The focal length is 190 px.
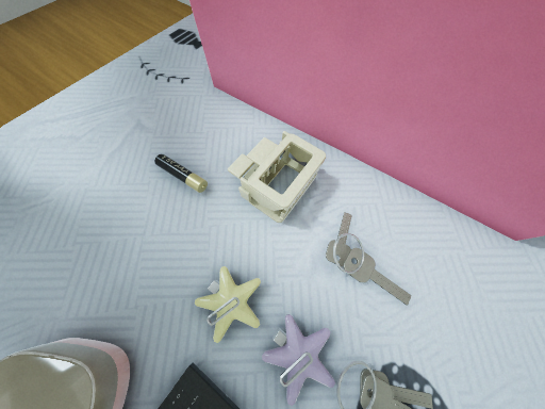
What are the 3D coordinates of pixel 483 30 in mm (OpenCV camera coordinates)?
(82, -67, 75)

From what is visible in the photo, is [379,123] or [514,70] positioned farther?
[379,123]

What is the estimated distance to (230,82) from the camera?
17.2 centimetres

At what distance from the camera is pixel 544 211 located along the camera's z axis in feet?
0.375

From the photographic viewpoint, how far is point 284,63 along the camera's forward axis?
130mm

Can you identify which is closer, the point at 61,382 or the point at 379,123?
the point at 61,382

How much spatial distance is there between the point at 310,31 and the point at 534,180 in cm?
14.7

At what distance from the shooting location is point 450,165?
12.4 centimetres

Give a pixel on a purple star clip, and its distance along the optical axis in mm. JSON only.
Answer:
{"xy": [301, 358], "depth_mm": 99}

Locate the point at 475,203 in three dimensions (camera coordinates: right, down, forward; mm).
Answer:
(141, 0, 135)

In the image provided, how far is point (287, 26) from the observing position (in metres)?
0.111

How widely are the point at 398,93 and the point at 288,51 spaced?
2.79 inches

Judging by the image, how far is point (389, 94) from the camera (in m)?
0.111

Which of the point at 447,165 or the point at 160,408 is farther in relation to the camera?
the point at 447,165

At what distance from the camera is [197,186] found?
13.8 centimetres

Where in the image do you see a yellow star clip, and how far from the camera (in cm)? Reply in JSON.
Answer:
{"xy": [236, 296], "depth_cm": 11.0}

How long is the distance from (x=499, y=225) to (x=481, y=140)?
7.7 cm

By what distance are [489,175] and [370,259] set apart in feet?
0.279

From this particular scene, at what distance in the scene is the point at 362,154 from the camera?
0.156 m
